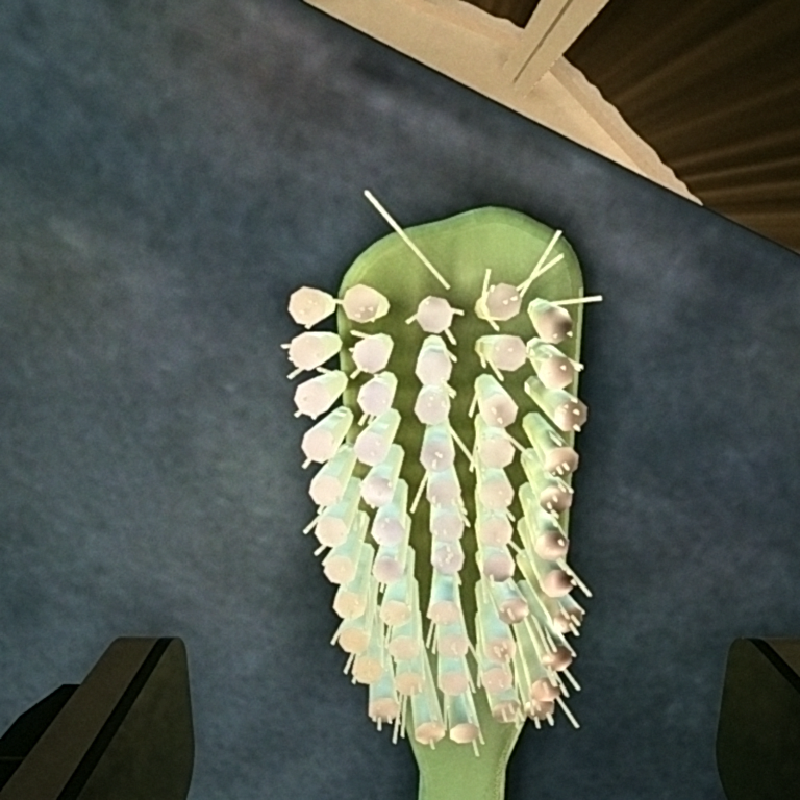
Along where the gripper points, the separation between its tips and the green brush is 0.006 m.
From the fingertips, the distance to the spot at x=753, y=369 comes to 0.063 m.
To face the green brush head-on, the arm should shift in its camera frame up.
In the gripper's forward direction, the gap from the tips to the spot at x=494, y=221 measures 0.016 m.
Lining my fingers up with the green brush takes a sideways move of 0.003 m to the right.
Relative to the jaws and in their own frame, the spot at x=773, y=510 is 0.051 m to the right, 0.015 m up and 0.024 m forward.
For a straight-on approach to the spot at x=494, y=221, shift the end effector 0.005 m to the right and 0.058 m up.
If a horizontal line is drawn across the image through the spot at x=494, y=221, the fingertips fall below it.
